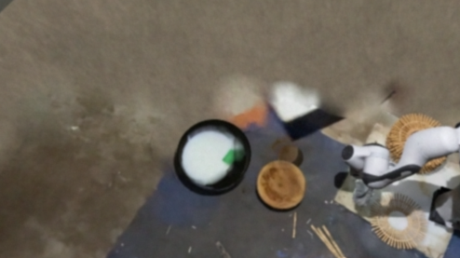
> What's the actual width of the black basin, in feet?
1.2
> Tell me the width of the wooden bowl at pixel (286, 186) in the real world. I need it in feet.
0.8
